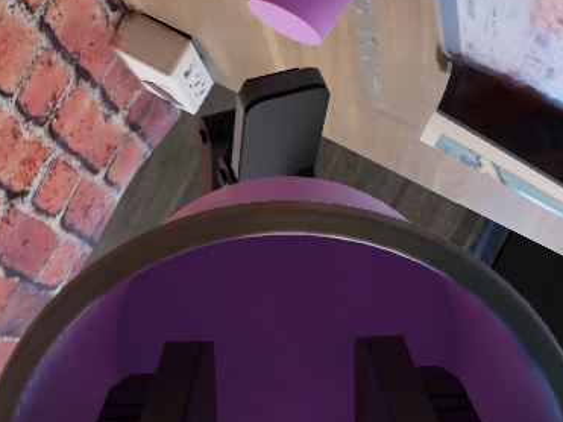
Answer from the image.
Query: Would you say the spot at pixel (231, 359) or the white box seen at (147, 55) is farther from the camera?
Result: the white box seen at (147, 55)
Query: Which sits further from the lens, the spot at pixel (73, 59) or the spot at pixel (52, 275)?
Result: the spot at pixel (52, 275)
Query: How distant is the spot at pixel (490, 154) from the white box seen at (147, 55)?
Result: 46.2 centimetres
Query: Is the gap between the camera and the spot at pixel (123, 58) smaller than 50 centimetres? Reply YES or NO.
Result: NO
Query: In this picture, how far from the camera is the spot at pixel (302, 267)?
Result: 17.5 centimetres
Query: Compute the depth of the spot at pixel (490, 154) in camera coordinates.
Result: 69.0 centimetres
